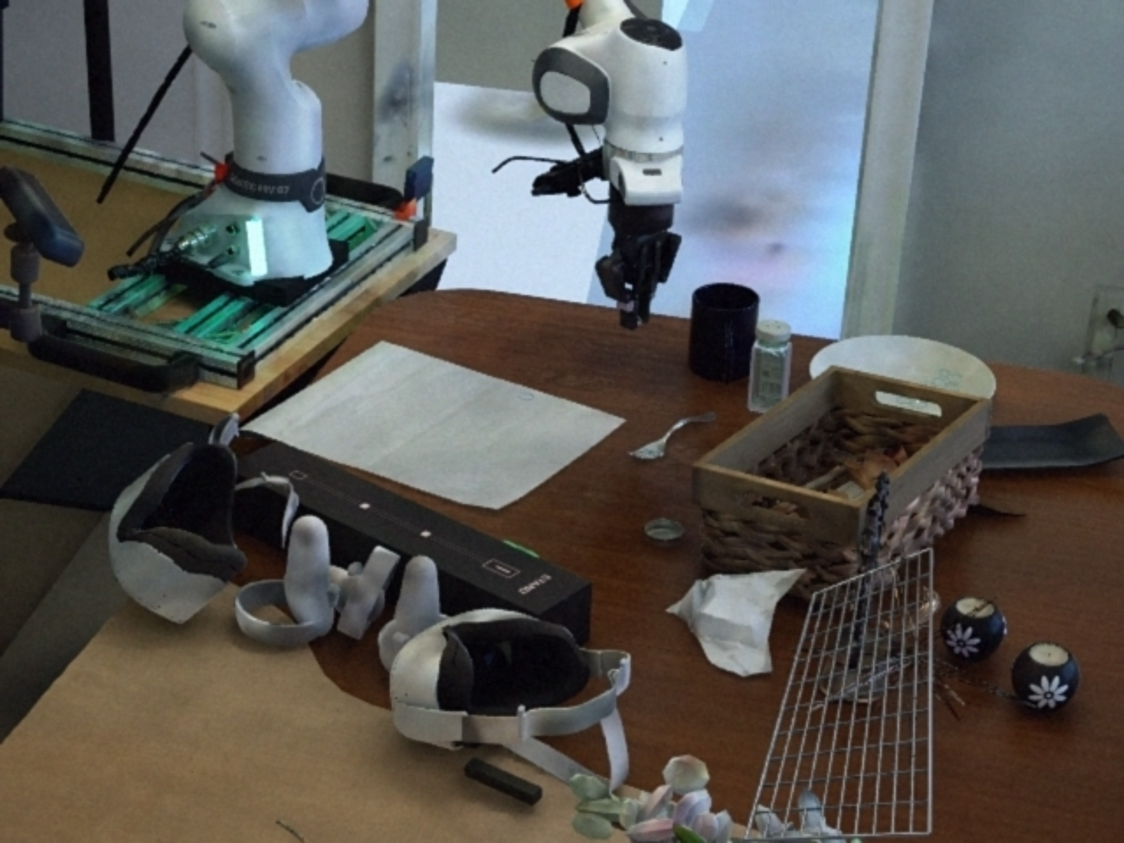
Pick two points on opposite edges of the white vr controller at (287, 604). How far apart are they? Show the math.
Actual size ≈ 11.0 cm
Endpoints: (258, 640), (330, 555)
Size in pixels = √((330 - 258)² + (640 - 555)²) = 111 px
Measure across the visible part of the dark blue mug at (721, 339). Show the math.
Actual size ≈ 12.3 cm
Endpoints: (718, 380), (727, 282)
Size in pixels = √((727 - 718)² + (380 - 282)²) = 98 px
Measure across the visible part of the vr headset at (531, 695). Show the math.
Actual size ≈ 21.5 cm
Endpoints: (396, 655), (621, 722)
Size in pixels = √((621 - 396)² + (722 - 655)²) = 235 px
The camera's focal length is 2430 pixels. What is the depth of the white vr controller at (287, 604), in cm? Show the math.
Depth = focal length × actual size / size in pixels = 2430 × 11.0 / 111 = 240.8 cm
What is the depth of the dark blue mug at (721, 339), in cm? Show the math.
Depth = focal length × actual size / size in pixels = 2430 × 12.3 / 98 = 305.0 cm
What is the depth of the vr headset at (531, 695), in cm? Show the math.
Depth = focal length × actual size / size in pixels = 2430 × 21.5 / 235 = 222.3 cm
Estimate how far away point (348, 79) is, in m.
4.550
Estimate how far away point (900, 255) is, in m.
4.483
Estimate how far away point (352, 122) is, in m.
4.587
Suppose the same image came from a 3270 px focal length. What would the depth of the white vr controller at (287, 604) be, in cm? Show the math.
Depth = focal length × actual size / size in pixels = 3270 × 11.0 / 111 = 324.1 cm
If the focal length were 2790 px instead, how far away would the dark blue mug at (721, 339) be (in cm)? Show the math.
Depth = focal length × actual size / size in pixels = 2790 × 12.3 / 98 = 350.2 cm
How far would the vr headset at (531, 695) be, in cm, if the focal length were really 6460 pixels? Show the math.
Depth = focal length × actual size / size in pixels = 6460 × 21.5 / 235 = 591.0 cm
